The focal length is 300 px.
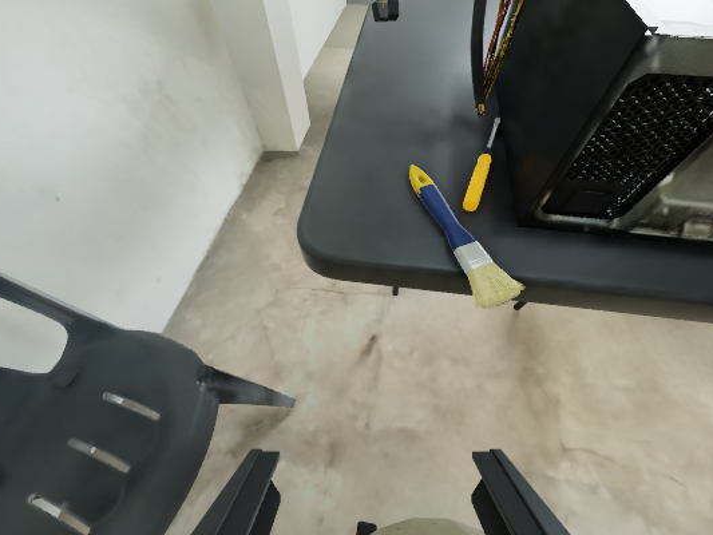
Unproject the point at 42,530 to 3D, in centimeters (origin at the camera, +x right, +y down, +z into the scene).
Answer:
(-46.5, 39.1, 46.4)

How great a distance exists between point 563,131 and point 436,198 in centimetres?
12.1

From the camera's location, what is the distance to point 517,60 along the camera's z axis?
37.3cm

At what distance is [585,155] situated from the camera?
23.9 centimetres

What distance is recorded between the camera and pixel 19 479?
1.675 feet

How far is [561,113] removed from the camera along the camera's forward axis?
0.249 metres

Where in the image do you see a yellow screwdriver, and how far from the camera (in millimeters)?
(475, 191), 321 millimeters

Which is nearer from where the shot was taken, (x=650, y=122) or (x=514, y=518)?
(x=514, y=518)

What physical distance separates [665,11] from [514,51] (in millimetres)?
209

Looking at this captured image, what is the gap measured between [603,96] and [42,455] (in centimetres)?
88.9

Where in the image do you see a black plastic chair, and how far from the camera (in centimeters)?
[15, 431], 54.9 centimeters

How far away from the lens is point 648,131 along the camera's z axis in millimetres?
223

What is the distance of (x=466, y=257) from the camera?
0.281 metres

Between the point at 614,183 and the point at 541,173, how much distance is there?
0.195 feet

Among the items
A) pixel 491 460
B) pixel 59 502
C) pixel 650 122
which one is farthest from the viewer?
pixel 59 502

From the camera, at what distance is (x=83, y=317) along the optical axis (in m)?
0.583

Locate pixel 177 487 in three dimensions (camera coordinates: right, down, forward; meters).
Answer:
(-0.278, 0.344, 0.481)

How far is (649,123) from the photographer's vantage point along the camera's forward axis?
8.29 inches

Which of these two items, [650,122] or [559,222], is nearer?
[650,122]
